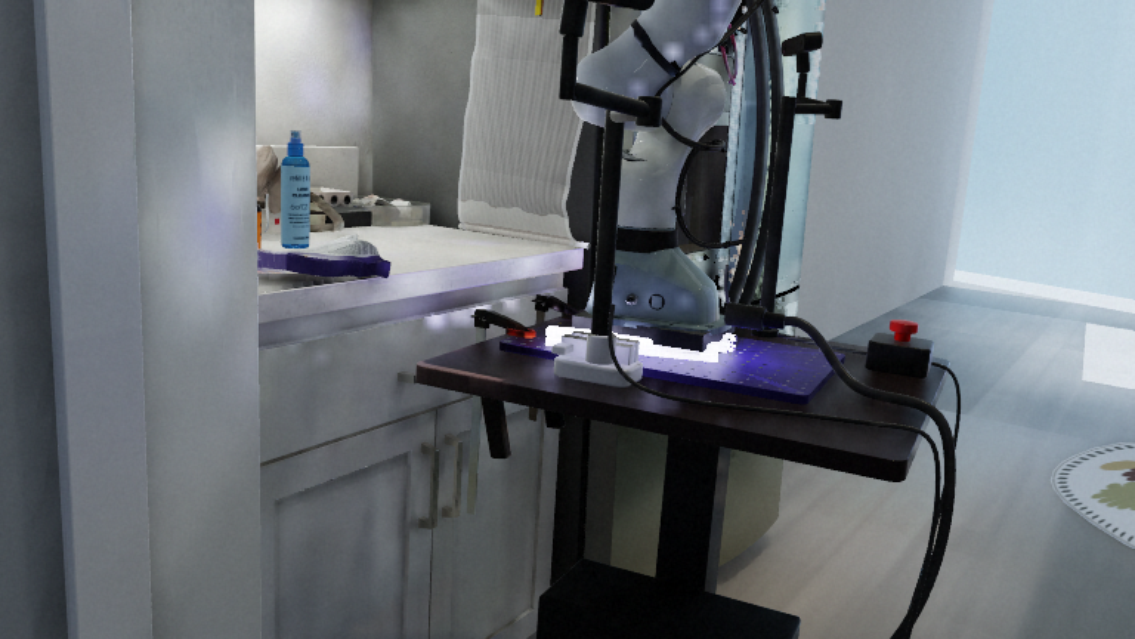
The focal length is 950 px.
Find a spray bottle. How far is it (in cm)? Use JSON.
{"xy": [290, 167], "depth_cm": 159.7}
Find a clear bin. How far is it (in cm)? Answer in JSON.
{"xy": [417, 219], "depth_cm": 205.5}
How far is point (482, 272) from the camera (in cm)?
161.8
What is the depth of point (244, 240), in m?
1.108
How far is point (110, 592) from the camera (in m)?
1.024
